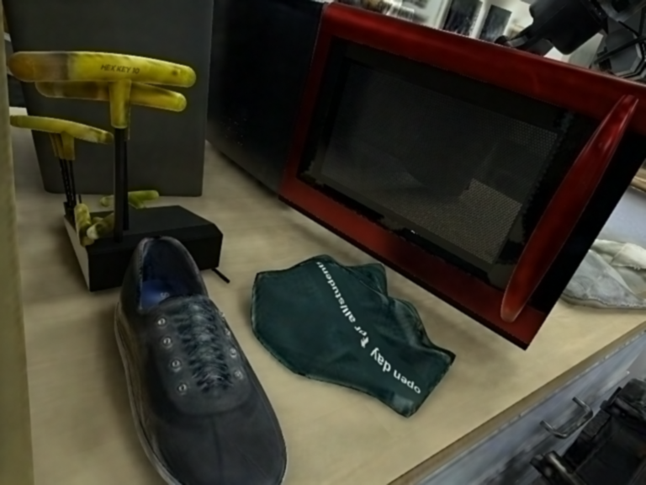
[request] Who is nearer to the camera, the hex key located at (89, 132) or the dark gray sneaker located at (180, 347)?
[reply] It's the dark gray sneaker.
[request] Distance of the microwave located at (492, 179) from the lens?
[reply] 439 mm, roughly.
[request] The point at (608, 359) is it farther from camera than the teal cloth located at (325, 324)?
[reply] yes
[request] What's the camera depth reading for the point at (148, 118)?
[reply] Maybe 534 mm.
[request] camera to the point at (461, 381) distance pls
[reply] 421 mm or so.
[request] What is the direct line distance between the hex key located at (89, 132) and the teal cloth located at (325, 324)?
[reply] It comes to 296 mm.
